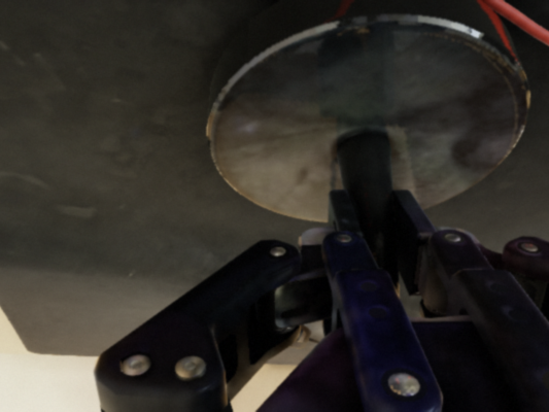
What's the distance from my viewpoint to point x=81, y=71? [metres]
0.188
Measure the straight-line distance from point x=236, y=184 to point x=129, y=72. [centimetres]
6.2
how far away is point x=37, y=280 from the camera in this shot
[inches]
12.6
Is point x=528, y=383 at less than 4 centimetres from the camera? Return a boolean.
false
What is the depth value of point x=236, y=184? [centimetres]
20.0
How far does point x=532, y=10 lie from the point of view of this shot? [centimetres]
16.5
